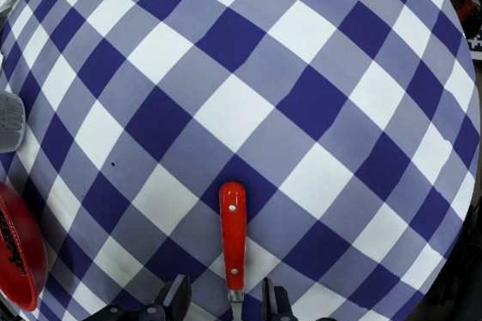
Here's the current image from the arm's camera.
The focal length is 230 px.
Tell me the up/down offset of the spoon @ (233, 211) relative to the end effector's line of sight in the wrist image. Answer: Target offset 0.049 m up.
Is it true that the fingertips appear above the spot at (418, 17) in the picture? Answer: No.
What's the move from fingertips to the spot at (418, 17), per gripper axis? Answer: 0.184 m right, 0.215 m up and 0.024 m forward to get there.
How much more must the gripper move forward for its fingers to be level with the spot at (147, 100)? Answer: About 0.030 m, forward only.
